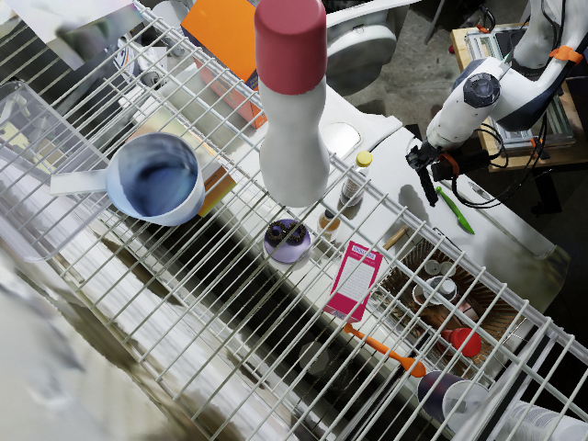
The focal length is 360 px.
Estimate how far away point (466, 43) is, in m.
1.406
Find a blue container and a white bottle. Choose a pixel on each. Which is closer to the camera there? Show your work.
Blue container: at (131, 183), depth: about 38.9 cm
White bottle: at (297, 118), depth: about 25.0 cm
Depths: 25.0 < 38.9
Closer: white bottle
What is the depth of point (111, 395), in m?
0.307
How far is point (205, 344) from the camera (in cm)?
73.3
